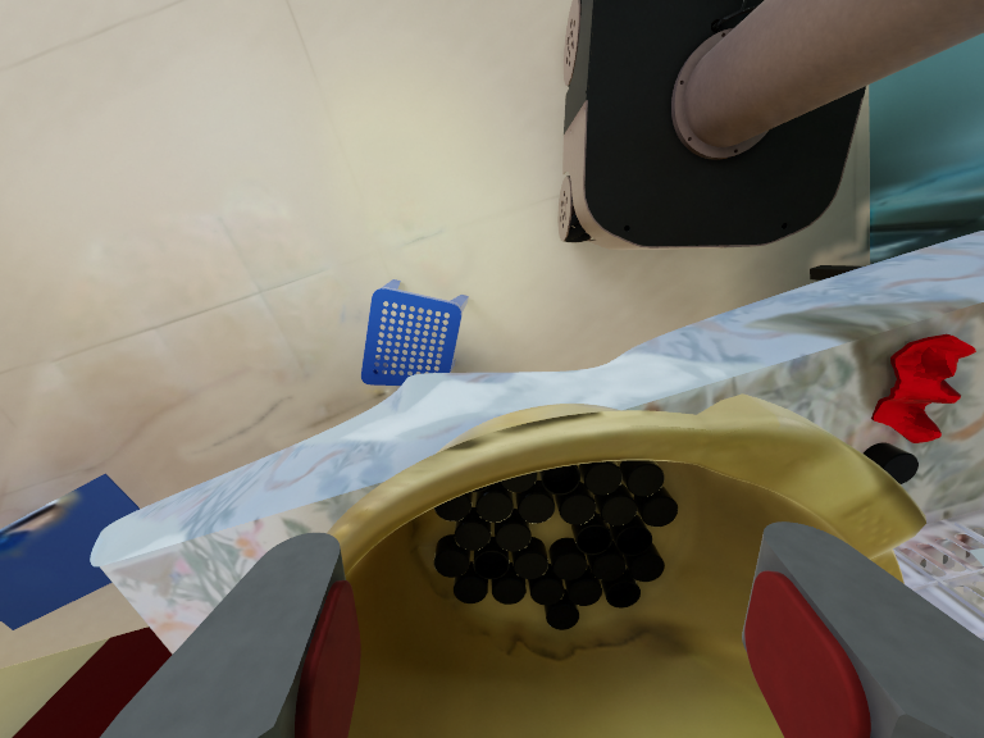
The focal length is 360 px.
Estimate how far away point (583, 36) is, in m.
0.645
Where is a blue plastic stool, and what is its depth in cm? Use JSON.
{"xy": [372, 373], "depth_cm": 82.8}
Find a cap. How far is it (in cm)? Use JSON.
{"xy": [536, 509], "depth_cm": 33.6}
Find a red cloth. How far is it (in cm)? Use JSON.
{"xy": [923, 377], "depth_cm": 30.7}
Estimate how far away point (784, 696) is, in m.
0.077
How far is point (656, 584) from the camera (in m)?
0.382
